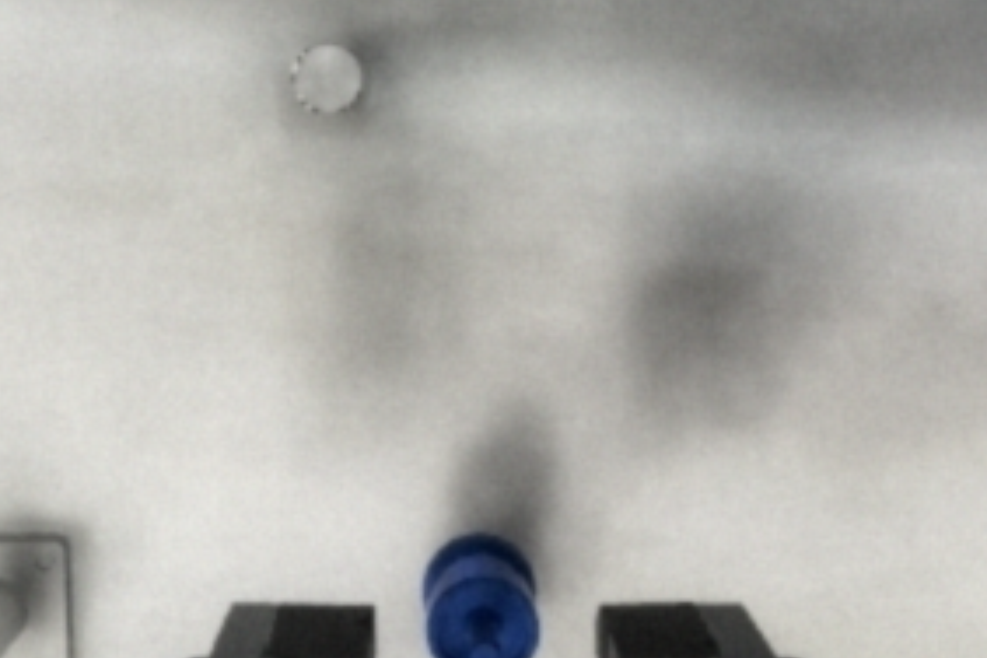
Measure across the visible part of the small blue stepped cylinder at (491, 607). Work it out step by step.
Physical size ≈ 1.2 cm
Edge pixels: (427, 613), (535, 604)
Size in pixels = sqrt((535 - 427)^2 + (613 - 604)^2) = 108 px
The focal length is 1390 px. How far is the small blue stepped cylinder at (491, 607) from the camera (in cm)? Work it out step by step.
Distance from the camera = focal length * physical size / size in pixels = 1390 * 1.2 / 108 = 15.4 cm
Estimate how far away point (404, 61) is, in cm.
16.4
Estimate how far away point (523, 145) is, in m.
0.165
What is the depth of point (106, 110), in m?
0.164
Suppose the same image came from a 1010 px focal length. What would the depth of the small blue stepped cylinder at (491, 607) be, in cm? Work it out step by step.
Distance from the camera = focal length * physical size / size in pixels = 1010 * 1.2 / 108 = 11.2 cm
